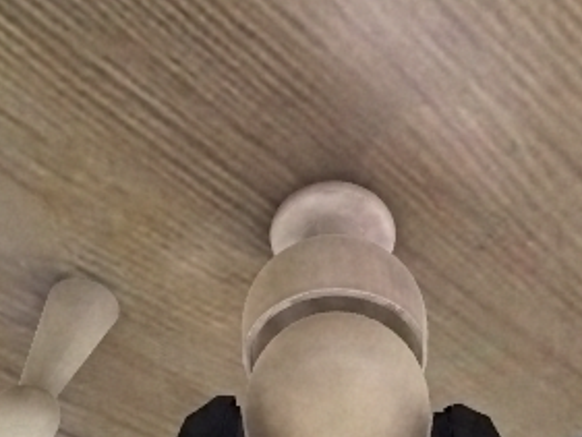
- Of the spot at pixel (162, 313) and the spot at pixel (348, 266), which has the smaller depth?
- The spot at pixel (348, 266)
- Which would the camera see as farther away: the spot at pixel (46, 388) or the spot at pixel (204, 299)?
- The spot at pixel (204, 299)
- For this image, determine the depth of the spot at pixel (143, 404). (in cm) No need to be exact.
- 24 cm
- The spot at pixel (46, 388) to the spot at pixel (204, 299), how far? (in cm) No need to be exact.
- 6 cm
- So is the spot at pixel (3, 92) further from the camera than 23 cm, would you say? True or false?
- False
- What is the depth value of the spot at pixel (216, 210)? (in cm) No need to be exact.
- 19 cm
